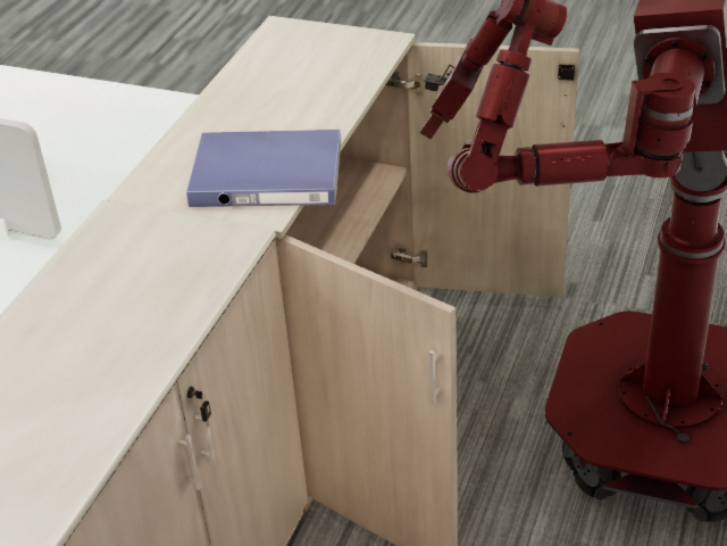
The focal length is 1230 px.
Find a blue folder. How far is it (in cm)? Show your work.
Pixel: (224, 180)
Endpoints: (192, 169), (338, 167)
Span in the image = sqrt((338 - 192)^2 + (169 - 167)^2) = 146 px
Real span: about 31.8 cm
Depth = focal length * real span / span in the image = 1230 * 31.8 / 146 = 267.9 cm
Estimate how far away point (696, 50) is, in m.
2.237
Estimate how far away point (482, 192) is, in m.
3.426
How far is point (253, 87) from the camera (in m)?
3.008
